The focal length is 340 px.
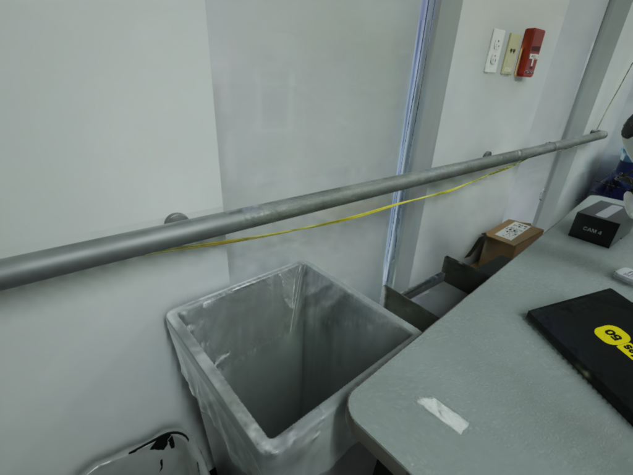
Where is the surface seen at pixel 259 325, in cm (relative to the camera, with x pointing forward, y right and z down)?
(80.5, -13.7, 21.0)

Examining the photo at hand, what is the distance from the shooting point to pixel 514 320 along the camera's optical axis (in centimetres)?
63.6

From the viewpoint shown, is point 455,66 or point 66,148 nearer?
point 66,148

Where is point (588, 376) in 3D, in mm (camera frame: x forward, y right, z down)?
(509, 414, 211)

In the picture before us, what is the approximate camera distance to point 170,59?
519 millimetres

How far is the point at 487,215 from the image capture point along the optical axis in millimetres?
1426

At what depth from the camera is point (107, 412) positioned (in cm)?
68.0

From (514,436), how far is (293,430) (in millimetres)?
283

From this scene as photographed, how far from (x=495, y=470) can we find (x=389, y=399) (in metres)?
0.140

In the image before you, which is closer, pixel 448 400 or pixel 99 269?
pixel 448 400

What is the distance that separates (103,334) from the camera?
61.4 cm

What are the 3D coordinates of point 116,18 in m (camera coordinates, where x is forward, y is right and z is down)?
(0.462, -0.276, -0.301)

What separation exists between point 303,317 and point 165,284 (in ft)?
1.240

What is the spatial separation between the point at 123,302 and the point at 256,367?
0.370m

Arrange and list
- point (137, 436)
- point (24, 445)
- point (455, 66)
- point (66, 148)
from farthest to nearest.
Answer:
1. point (455, 66)
2. point (137, 436)
3. point (24, 445)
4. point (66, 148)

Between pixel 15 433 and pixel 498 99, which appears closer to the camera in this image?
pixel 15 433

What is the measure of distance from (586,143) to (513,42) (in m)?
1.206

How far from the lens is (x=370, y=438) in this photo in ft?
1.379

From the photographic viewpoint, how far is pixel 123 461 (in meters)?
0.673

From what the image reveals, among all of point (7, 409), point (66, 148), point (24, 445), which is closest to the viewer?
point (66, 148)

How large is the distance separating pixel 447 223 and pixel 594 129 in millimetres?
1295

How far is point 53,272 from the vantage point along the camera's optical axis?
45.4 cm

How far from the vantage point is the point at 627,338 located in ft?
1.758
